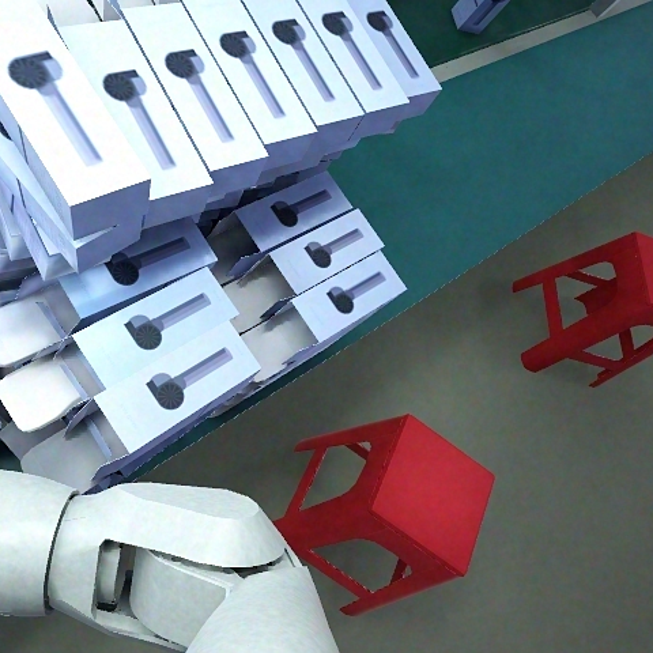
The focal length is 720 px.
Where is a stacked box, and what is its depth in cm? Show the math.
Location: (342, 304)
Opposite edges: (304, 292), (331, 337)
Size in pixels = sqrt((331 - 304)**2 + (337 - 292)**2) = 52 px
Actual size ~ 6.9 cm
Distance from the camera = focal length * actual size / size in pixels = 720 * 6.9 / 52 = 95.5 cm
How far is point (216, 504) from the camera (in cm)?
54.8
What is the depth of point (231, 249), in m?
1.007
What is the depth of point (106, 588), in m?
0.532
